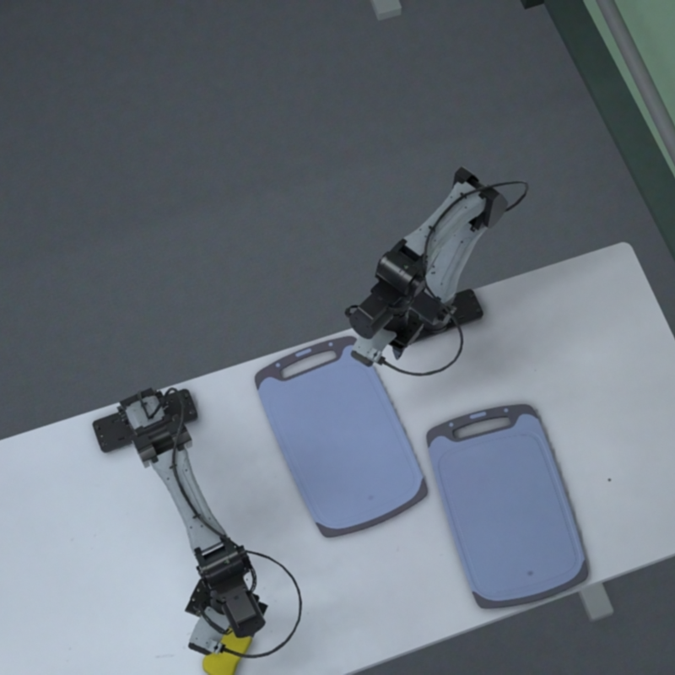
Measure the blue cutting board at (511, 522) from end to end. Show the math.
Physical span ≈ 40.1 cm
Edges: (474, 411), (537, 600)
Span in pixels = √((537 - 474)² + (600 - 411)²) = 199 px
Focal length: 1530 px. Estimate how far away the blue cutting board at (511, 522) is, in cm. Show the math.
Distance = focal length · physical span / span in pixels = 1530 · 40.1 / 199 = 308.3 cm
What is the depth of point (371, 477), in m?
3.02
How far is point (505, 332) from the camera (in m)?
3.18
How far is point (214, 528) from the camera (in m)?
2.58
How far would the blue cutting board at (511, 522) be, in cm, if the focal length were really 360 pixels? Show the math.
Distance = focal length · physical span / span in pixels = 360 · 40.1 / 199 = 72.5 cm
